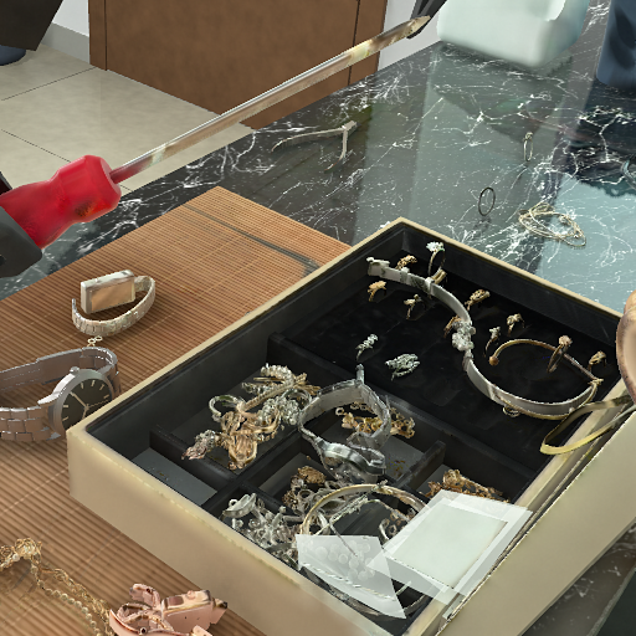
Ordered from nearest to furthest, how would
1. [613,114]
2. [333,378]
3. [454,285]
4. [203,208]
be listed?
[333,378] → [454,285] → [203,208] → [613,114]

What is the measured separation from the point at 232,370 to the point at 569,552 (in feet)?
0.845

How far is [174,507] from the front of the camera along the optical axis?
41.2 cm

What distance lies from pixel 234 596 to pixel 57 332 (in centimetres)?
21.3

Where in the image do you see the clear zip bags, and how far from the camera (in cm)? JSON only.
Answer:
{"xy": [334, 563], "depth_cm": 39.5}

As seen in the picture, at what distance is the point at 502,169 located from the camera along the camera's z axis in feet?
2.594

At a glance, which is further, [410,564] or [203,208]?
[203,208]

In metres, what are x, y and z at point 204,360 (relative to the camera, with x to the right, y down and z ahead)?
(-0.056, 0.021, 0.494)

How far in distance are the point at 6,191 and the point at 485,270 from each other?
1.039 ft

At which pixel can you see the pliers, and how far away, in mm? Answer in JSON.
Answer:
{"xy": [308, 137], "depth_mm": 792}

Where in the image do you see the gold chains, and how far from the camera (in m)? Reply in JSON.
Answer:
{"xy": [27, 547], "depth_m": 0.417}

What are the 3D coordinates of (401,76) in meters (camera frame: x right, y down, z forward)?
(0.077, -0.222, 0.927)

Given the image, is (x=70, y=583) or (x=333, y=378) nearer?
(x=70, y=583)

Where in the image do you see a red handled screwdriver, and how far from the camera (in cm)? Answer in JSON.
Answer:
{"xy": [34, 203], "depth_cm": 35.0}

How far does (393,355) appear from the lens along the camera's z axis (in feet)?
1.753

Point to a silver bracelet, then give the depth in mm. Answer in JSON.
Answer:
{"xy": [375, 268], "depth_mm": 589}

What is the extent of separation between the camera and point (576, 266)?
2.235ft

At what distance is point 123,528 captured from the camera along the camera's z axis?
17.51 inches

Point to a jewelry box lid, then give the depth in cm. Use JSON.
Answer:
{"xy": [605, 476], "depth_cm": 27.6}

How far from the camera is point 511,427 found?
496mm

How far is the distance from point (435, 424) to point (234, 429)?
98mm

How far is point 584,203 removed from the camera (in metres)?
0.758

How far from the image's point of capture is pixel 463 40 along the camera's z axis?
3.234 ft
